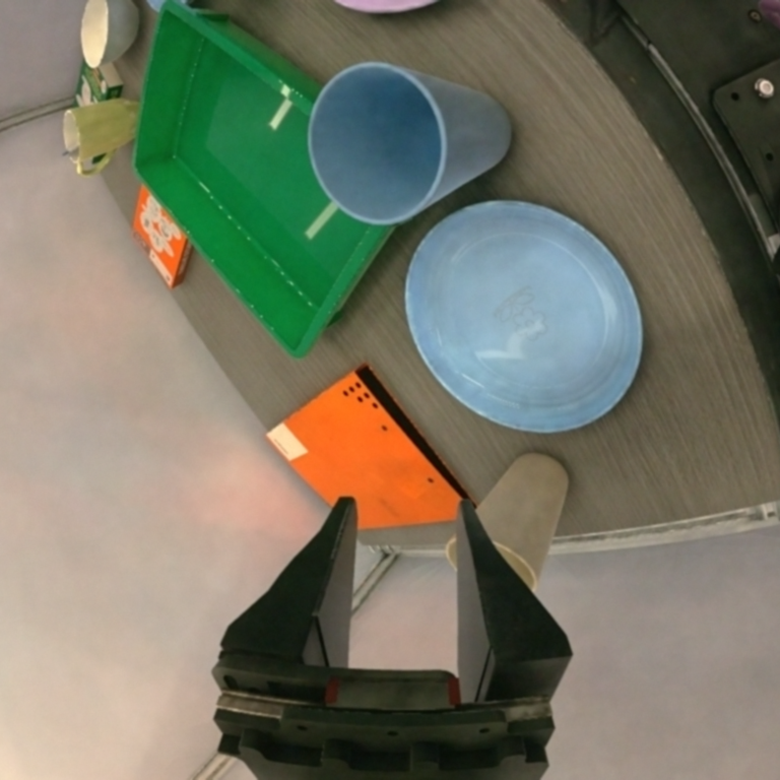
- The spot at pixel (344,330): how far in front of the fingers, along the direction the hand points? Measure in meters.
- 0.333 metres
- Is the large orange flat box @ (343,445) located at the right of the gripper, in this picture?
- no
- Ignoring left-right and up-down, how far ahead of the fingers along the approach axis is the large orange flat box @ (343,445)? Measure in meters.
- 0.381 metres
- Along the gripper frame's vertical axis, how far is the blue cup @ (374,112) from where the gripper points? Measure in meters.
- up 0.196 metres
- As the gripper's camera sees it, which way, up or down, to aim at the spot at pixel (526,156)?
- up
